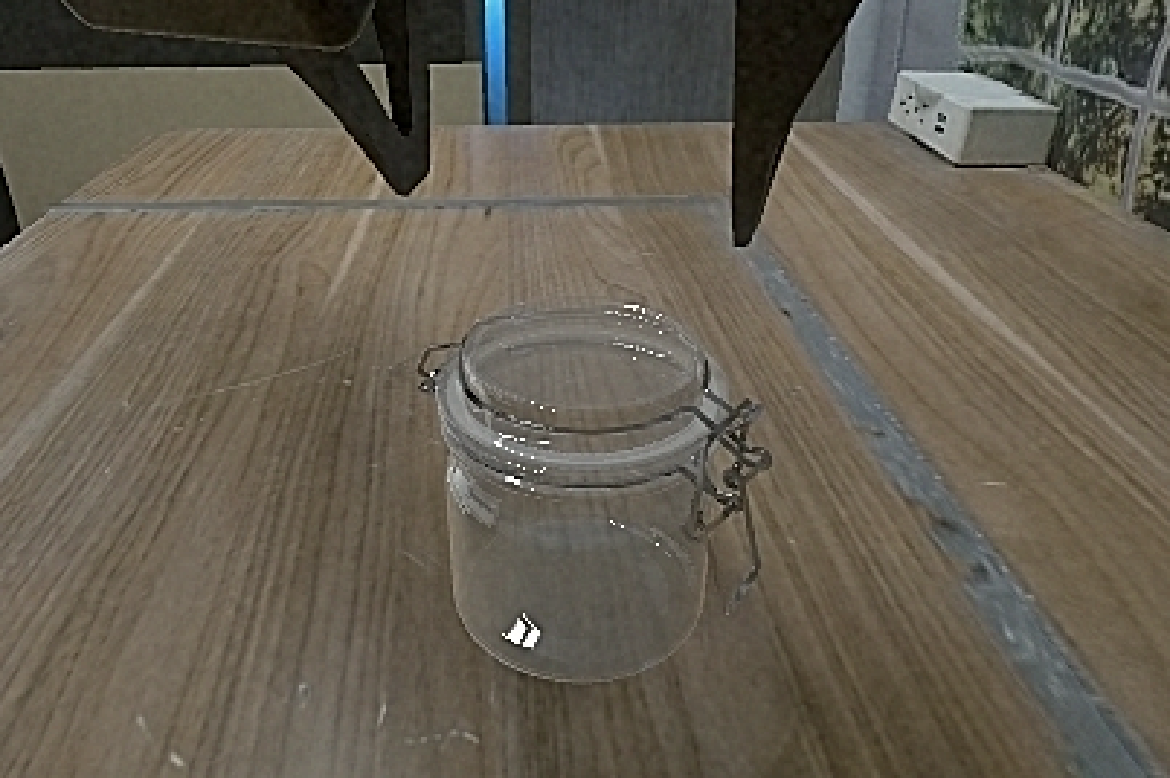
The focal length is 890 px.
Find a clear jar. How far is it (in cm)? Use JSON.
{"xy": [544, 407], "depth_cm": 21.4}
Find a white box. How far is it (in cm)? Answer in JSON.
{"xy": [1011, 134], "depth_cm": 67.2}
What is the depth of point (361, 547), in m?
0.304
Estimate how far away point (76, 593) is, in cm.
28.5
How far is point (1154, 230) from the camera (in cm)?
56.9
